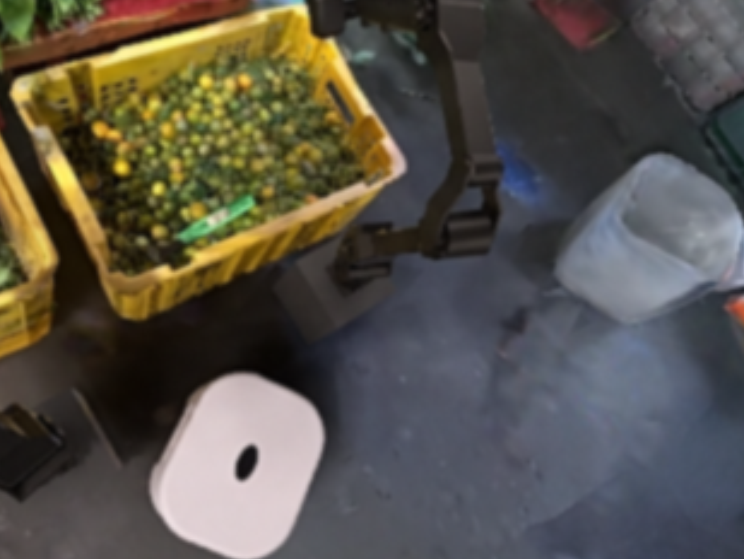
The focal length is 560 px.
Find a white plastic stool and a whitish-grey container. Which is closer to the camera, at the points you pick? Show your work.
White plastic stool: at (201, 490), depth ≈ 82.8 cm
Whitish-grey container: at (668, 218), depth ≈ 130.2 cm
Compare the depths: 82.8 < 130.2
Closer: white plastic stool
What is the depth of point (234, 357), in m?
1.102
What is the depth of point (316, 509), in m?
1.066
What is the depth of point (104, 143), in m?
0.945
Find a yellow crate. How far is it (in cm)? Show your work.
Position in the image: (319, 208)
Edge pixels: (63, 207), (351, 77)
Size in the image = √((351 − 63)² + (207 − 77)²) = 316 px
Real size ≈ 52.9 cm
Distance = focal length × real size / size in the image = 560 × 52.9 / 316 = 93.7 cm
